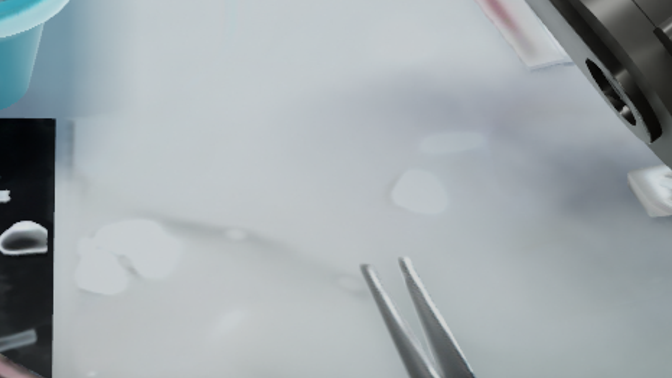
- So which is further, the black mat at column 26, row 153 or pixel column 662, row 23?
- The black mat at column 26, row 153.
- Which one's nearer, pixel column 434, row 339 or pixel column 656, row 54?
- Pixel column 656, row 54.
- What is the depth value of pixel column 49, row 191 in centimetres? Roughly is fine.
- 134 cm.
